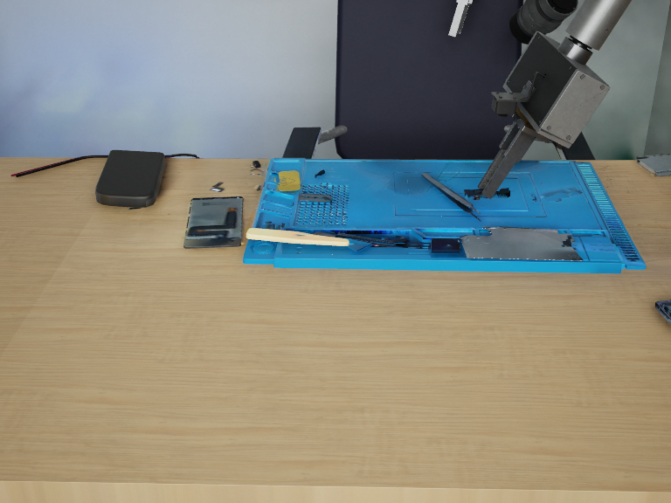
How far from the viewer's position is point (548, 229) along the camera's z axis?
1045mm

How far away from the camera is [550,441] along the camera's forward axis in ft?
2.377

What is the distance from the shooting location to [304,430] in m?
0.739

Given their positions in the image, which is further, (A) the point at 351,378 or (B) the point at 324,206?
(B) the point at 324,206

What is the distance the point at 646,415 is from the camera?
0.753m

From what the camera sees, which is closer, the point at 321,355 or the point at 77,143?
the point at 321,355

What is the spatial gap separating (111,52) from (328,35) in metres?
0.600

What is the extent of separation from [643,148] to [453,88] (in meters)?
1.074

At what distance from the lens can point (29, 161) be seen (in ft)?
4.139

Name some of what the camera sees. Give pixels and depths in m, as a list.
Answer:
- metal shield plate [497,246]: 0.990 m
- grey tweezers [428,177]: 1.182 m
- cream tool handle [319,240]: 1.005 m
- dark grey rounded slab [114,184]: 1.146 m

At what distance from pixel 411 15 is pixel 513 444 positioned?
110.3 centimetres

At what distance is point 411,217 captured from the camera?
1.082 metres

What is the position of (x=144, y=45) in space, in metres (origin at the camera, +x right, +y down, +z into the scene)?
(-0.524, -0.565, 2.384)

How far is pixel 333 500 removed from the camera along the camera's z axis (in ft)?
2.257

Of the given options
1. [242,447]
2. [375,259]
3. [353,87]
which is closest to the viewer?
[242,447]

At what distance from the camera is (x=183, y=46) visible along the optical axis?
238.4cm

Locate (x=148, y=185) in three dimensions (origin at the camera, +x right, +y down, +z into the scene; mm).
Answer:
(-245, -87, 1143)

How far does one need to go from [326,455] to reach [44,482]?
0.739 feet
